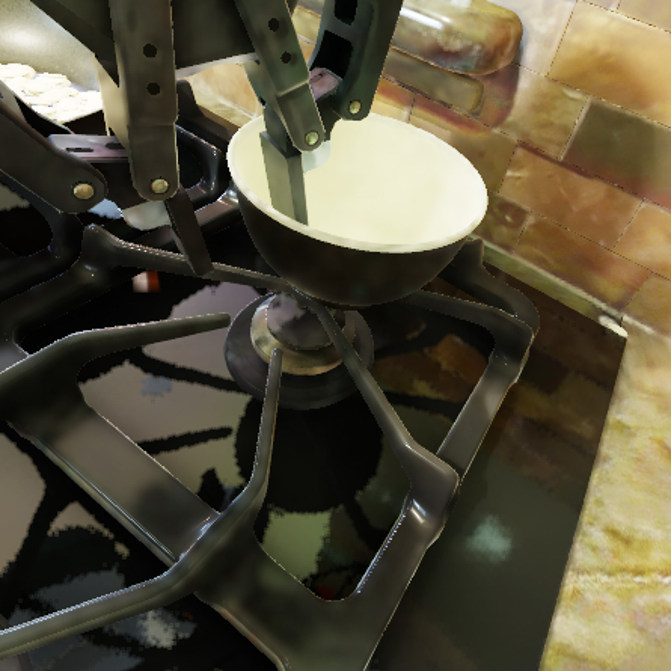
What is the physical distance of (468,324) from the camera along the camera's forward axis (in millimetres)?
315

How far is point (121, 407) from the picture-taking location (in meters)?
0.252

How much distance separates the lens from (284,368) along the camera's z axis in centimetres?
26.0

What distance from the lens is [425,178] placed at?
0.784ft

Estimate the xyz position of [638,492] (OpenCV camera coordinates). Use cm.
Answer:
(17.3, 8.8, 25.4)

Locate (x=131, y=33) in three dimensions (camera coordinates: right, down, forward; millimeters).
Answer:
(-45, -69, 106)

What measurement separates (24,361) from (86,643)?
103 millimetres

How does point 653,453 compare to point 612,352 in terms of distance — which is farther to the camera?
point 612,352

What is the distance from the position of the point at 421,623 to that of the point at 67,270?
0.240 meters

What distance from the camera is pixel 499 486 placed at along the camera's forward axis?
24.4cm

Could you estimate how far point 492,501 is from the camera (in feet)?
0.783

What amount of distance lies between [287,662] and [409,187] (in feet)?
0.688

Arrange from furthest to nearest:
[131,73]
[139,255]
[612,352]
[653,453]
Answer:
1. [612,352]
2. [653,453]
3. [139,255]
4. [131,73]

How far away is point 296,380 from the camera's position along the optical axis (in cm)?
26.6

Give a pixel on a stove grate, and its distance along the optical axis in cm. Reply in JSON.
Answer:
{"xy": [260, 602], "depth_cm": 18.0}

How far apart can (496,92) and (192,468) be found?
0.312m

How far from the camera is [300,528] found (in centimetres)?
22.4

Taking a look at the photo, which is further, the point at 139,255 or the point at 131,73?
the point at 139,255
